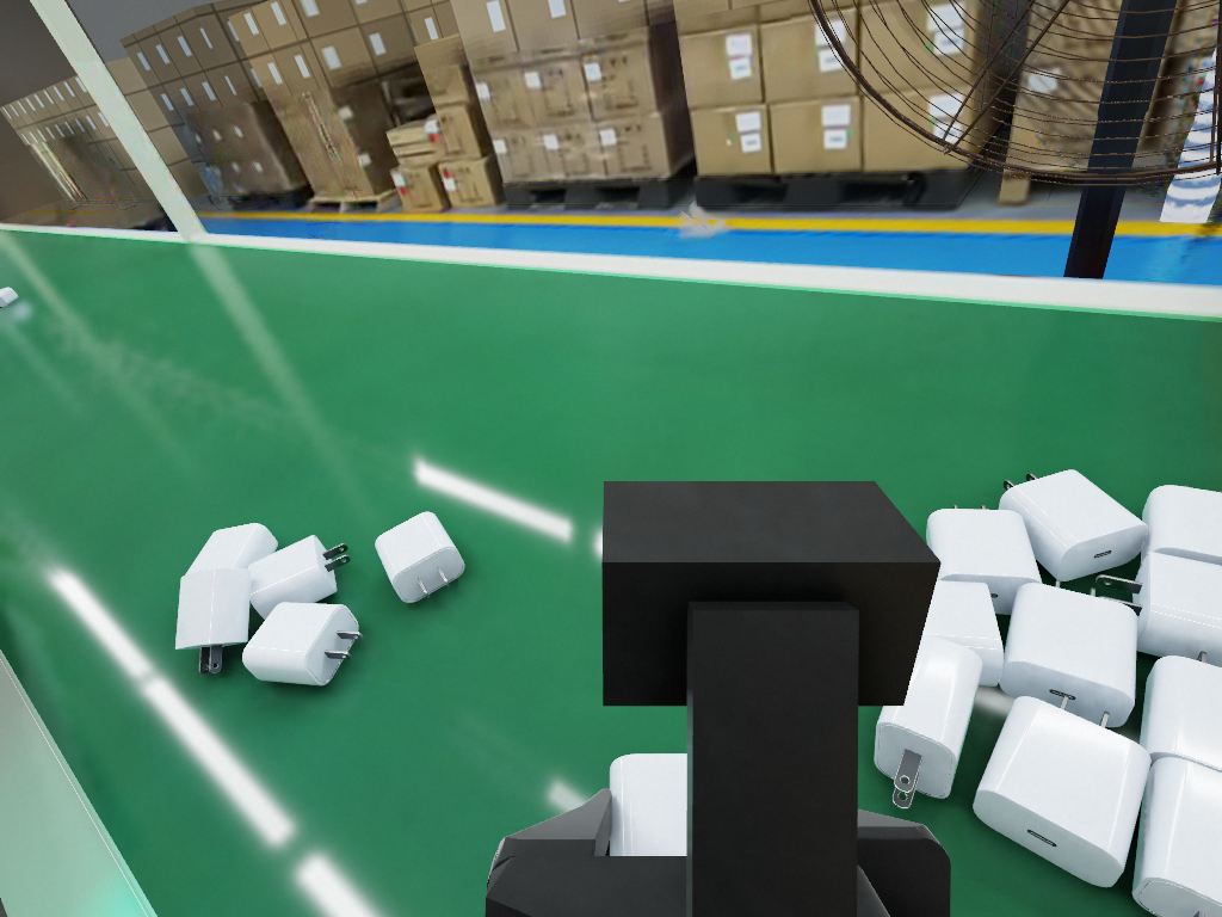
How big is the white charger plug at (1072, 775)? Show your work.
Real span ≈ 4.9 cm
Endpoints: (1039, 856), (1094, 723)
Span in the image = √((1094 − 1039)² + (856 − 723)²) = 144 px
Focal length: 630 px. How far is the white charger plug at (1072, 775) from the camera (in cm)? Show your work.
Distance = focal length × real span ÷ span in the image = 630 × 4.9 ÷ 144 = 21.4 cm
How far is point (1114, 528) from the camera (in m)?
0.285
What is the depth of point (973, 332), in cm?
47.7
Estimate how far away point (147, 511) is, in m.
0.539
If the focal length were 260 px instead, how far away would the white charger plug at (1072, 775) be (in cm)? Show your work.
Distance = focal length × real span ÷ span in the image = 260 × 4.9 ÷ 144 = 8.8 cm
